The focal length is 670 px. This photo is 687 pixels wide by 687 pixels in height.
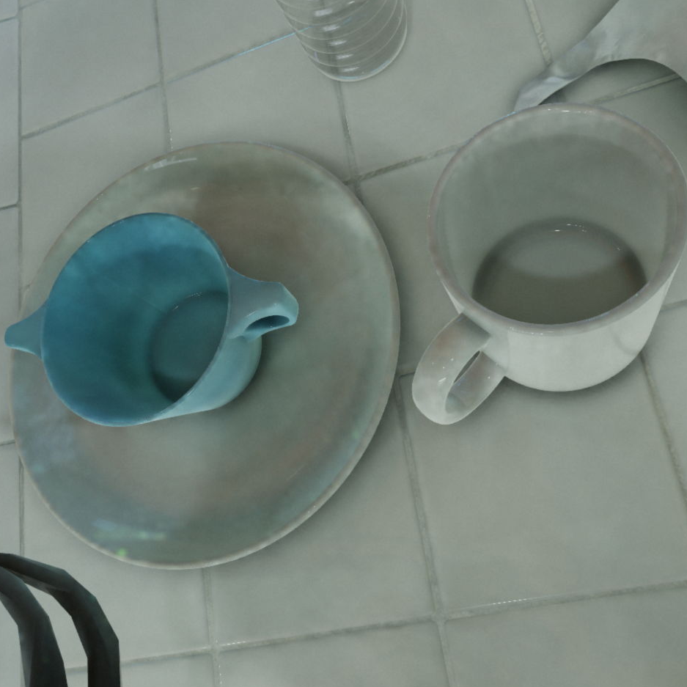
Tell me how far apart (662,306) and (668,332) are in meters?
0.012

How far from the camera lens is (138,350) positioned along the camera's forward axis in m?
0.353

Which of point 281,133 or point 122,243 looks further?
point 281,133

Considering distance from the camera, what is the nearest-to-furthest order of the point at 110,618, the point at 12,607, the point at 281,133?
the point at 12,607
the point at 110,618
the point at 281,133

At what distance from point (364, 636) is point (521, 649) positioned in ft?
0.226

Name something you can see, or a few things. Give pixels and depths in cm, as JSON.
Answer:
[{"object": "white mug", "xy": [554, 251], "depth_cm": 31.1}, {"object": "teal cup", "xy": [178, 334], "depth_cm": 35.9}]

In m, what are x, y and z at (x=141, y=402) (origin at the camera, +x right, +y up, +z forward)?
(-0.100, -0.029, 0.329)

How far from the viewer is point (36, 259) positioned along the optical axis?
1.383 ft

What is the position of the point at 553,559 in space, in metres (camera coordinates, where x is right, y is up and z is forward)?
(0.089, -0.092, 0.286)

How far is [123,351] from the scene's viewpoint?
1.132ft

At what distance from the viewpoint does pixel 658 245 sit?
0.250 meters

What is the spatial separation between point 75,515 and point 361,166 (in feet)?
0.766

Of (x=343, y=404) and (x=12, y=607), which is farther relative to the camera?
(x=343, y=404)

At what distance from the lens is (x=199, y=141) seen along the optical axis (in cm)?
40.4

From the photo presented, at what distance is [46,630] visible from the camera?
104 mm

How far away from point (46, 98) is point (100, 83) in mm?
44

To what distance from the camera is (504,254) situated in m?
0.317

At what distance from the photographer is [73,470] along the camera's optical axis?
0.352 meters
